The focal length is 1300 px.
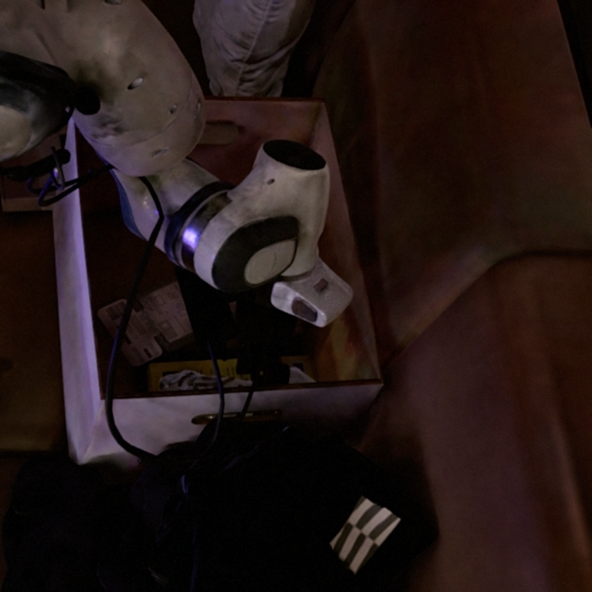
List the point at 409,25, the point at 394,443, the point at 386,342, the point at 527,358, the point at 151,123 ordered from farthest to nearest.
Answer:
the point at 409,25 > the point at 386,342 > the point at 394,443 > the point at 527,358 > the point at 151,123

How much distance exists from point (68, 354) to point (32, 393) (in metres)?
0.107

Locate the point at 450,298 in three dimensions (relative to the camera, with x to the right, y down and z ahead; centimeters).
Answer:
(16.6, 0.3, 139.5)

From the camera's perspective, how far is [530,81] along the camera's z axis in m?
1.479

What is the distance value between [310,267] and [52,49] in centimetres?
48.2

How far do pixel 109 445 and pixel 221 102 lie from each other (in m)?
0.433

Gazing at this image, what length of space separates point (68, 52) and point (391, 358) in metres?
0.611

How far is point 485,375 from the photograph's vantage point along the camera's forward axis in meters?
1.282

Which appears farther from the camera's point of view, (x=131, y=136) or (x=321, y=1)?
(x=321, y=1)

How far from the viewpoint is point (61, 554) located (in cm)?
138.7

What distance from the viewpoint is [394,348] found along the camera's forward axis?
4.834ft

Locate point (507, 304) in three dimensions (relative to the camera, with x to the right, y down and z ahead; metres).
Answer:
(0.211, 0.009, 1.296)

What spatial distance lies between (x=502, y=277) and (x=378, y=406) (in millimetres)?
226

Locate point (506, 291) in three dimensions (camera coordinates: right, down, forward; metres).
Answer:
(0.211, -0.004, 1.305)

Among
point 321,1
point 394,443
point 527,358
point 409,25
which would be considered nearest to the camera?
point 527,358

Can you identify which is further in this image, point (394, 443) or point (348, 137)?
point (348, 137)

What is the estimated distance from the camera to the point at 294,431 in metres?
1.305

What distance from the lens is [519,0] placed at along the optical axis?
5.129ft

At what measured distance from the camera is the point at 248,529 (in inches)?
48.80

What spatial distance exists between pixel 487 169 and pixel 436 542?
1.314 feet

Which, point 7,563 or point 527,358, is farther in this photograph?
point 7,563

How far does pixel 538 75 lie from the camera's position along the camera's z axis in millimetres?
1487

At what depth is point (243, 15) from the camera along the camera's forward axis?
1.814 m
